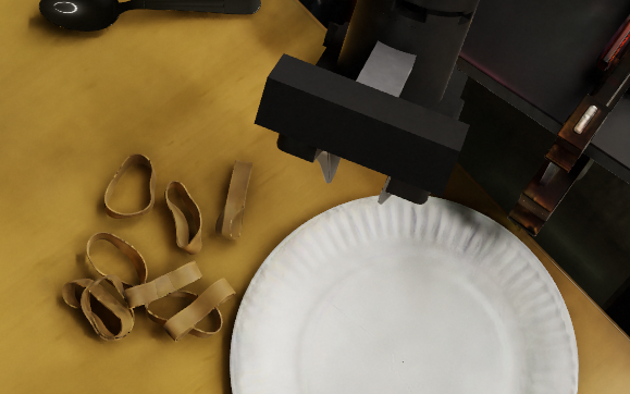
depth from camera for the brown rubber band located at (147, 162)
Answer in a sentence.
I'd say 85.7 cm.

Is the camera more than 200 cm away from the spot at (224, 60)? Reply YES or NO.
NO.

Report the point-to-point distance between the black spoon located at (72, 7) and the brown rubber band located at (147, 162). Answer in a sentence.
I get 13.5 cm.

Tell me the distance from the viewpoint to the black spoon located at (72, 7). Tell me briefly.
Maybe 89.6 cm.

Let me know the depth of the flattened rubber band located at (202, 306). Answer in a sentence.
I'd say 81.0 cm.

